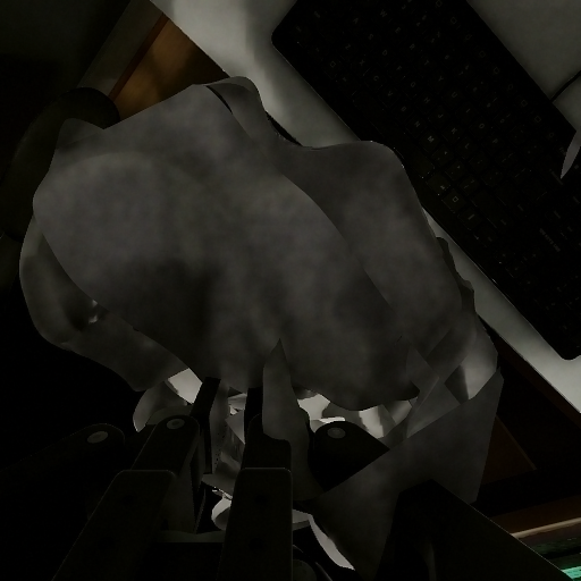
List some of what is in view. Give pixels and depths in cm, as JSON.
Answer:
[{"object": "grey white towel", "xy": [149, 270], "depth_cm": 10.0}]

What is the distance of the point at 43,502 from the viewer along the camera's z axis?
0.09 metres

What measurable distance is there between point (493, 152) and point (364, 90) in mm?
134

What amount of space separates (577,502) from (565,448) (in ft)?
0.41

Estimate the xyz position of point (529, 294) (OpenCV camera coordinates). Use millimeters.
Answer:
(246, 4, 374)

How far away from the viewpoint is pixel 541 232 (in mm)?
355

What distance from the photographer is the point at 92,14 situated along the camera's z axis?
0.86 meters

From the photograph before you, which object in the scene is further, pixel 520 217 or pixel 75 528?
pixel 520 217

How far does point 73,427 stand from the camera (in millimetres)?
465

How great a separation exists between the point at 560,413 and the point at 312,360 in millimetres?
707

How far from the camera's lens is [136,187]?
10.2 centimetres

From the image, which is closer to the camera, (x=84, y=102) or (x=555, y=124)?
(x=555, y=124)

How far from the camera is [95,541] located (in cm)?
6.1

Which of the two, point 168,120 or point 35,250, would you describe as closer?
point 168,120

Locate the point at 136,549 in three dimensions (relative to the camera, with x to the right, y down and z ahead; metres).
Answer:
(-0.026, 0.043, 0.060)

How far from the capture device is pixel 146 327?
0.11 meters

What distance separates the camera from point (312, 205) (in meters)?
0.12

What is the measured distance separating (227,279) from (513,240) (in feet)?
1.15
